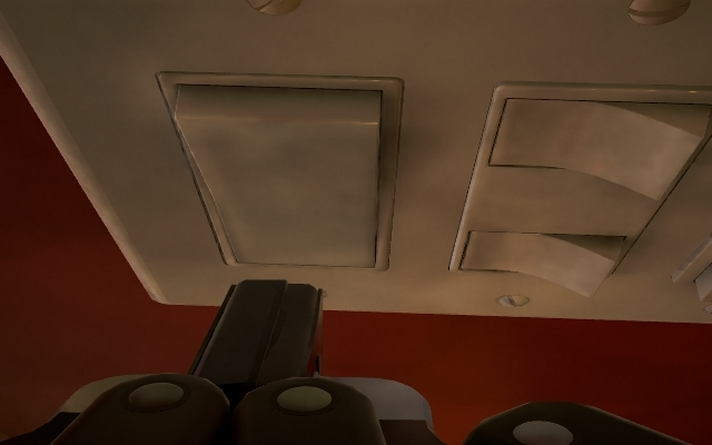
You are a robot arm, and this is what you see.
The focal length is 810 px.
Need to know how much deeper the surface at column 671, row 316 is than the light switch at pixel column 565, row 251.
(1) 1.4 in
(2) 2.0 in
1
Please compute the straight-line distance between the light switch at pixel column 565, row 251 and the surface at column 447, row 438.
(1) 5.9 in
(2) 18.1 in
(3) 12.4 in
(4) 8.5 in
4
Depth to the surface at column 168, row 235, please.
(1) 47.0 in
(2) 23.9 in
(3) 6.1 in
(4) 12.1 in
3
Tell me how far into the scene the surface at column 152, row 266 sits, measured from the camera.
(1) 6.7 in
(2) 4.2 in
1
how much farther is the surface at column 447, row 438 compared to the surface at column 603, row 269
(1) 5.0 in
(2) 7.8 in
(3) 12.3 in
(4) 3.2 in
2
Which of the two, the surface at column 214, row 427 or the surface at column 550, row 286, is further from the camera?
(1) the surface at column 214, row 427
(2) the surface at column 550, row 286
2
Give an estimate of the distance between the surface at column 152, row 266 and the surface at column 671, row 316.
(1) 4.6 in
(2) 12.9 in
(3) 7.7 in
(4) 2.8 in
1
